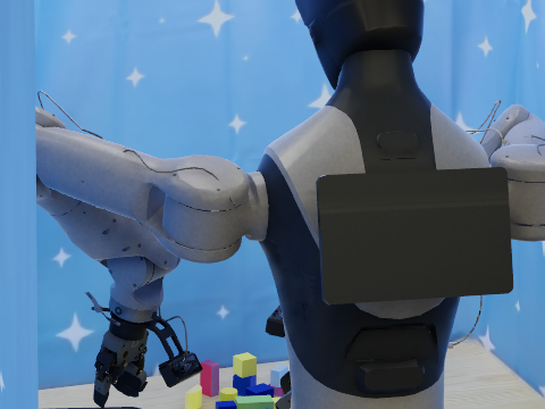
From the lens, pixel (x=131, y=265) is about 4.03 m away.
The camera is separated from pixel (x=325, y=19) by 3.76 m.
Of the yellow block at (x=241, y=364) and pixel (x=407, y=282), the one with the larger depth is the yellow block at (x=241, y=364).
